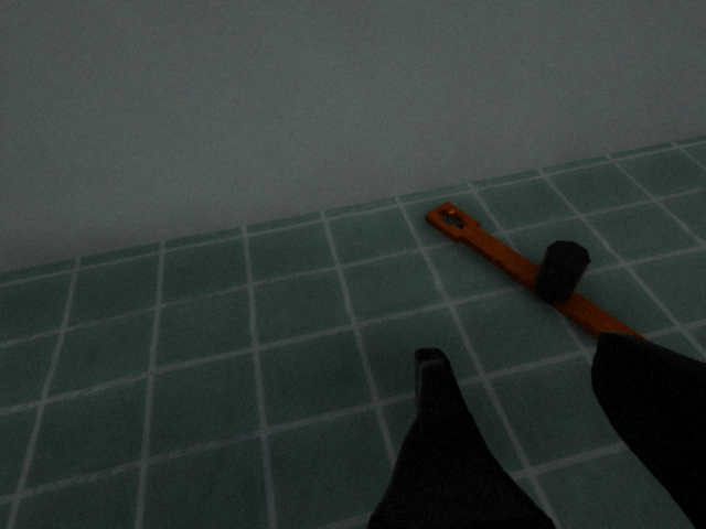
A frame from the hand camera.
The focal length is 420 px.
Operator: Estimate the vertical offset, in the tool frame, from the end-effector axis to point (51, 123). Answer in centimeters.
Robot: 6.4 cm up
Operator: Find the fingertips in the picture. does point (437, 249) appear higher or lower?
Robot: higher
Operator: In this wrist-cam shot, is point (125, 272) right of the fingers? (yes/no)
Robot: no
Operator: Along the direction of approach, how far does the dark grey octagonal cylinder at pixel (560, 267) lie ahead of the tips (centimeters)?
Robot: 6.7 cm
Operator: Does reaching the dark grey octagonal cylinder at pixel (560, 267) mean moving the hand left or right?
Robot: right
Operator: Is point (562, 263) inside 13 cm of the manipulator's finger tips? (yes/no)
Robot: yes
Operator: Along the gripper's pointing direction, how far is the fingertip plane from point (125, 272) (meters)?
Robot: 0.122 m
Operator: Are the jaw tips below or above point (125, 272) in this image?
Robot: below
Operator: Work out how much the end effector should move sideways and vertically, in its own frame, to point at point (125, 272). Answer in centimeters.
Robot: 16.7 cm left, then 1.4 cm down
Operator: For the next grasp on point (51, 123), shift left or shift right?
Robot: left
